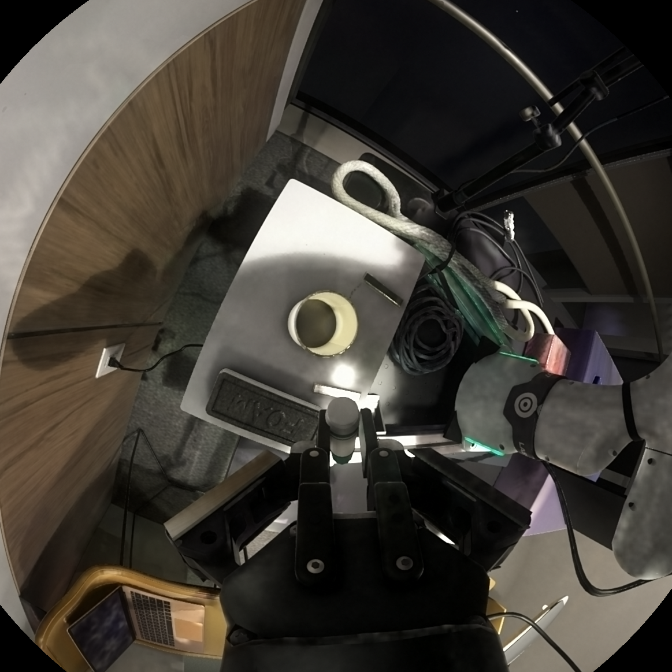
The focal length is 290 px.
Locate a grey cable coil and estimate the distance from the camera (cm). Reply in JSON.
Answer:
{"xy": [440, 297], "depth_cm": 42.0}

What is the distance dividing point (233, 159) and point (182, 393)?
3.086ft

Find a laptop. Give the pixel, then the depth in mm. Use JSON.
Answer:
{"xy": [164, 611], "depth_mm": 383}

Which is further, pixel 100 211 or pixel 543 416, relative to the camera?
pixel 100 211

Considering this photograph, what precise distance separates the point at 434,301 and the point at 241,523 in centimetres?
40.0

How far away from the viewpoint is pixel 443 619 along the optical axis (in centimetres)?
4.7

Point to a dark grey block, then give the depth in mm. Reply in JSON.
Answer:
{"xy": [272, 404], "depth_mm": 291}

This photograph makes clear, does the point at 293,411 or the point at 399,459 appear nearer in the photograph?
the point at 399,459

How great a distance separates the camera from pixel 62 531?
16.32 inches

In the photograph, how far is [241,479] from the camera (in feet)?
0.33

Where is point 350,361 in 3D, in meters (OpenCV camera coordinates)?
(0.017, 0.030, 0.341)

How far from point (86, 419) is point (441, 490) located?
838 mm

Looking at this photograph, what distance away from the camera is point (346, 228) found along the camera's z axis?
33.2 cm

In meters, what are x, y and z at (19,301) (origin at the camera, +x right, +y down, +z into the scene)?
(-0.401, -0.048, 0.206)

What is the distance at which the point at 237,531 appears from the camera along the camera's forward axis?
9.4 cm

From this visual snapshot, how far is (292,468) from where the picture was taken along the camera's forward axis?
11.6 centimetres

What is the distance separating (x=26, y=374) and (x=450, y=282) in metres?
0.66

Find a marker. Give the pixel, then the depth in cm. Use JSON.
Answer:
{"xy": [345, 416], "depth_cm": 13.9}

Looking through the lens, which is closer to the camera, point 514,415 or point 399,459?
point 399,459

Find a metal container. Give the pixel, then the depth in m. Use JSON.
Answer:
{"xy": [329, 336], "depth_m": 0.328}

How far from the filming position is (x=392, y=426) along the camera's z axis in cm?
41.6

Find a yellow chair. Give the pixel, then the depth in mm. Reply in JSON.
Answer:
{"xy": [102, 574], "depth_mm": 313}

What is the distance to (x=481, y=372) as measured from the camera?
390 mm
